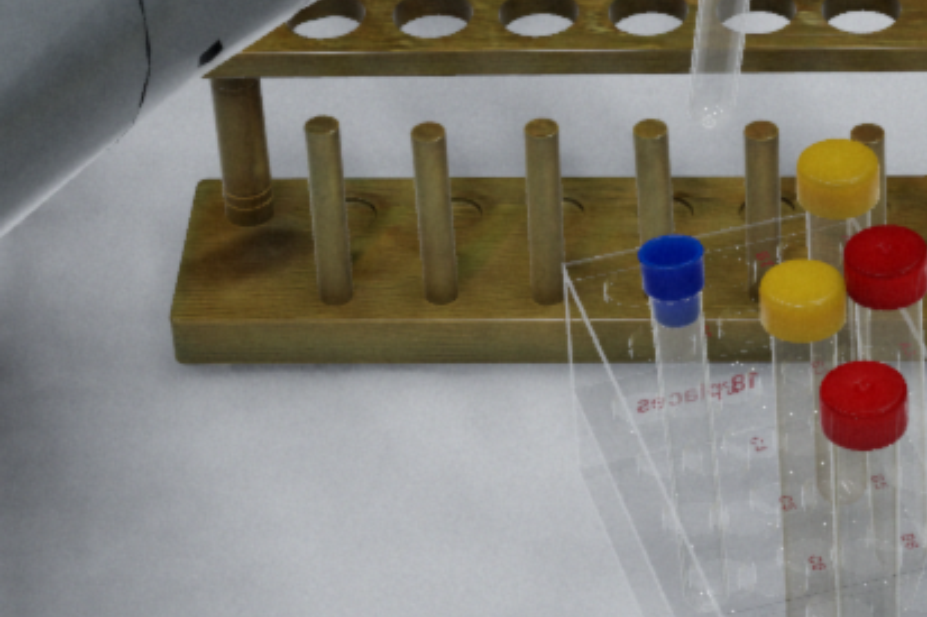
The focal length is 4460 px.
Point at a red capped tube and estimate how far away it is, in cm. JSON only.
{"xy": [867, 530], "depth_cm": 106.0}
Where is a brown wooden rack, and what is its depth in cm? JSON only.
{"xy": [261, 283], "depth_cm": 125.5}
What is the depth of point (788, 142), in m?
1.333
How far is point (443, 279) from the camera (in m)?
1.241
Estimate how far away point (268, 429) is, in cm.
123.1
